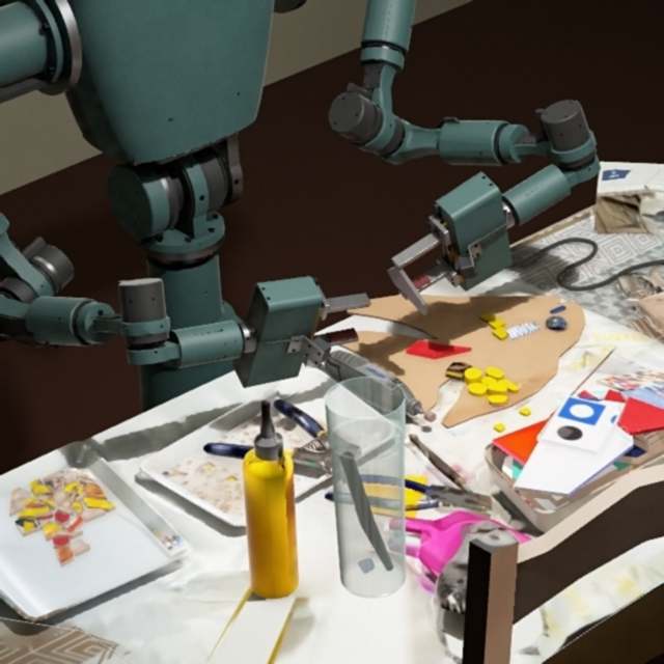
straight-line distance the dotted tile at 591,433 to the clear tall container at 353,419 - 40 cm
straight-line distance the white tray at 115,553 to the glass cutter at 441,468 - 42 cm
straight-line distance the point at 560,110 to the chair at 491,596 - 94 cm
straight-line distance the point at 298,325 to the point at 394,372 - 26 cm
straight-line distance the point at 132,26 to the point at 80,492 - 60 cm
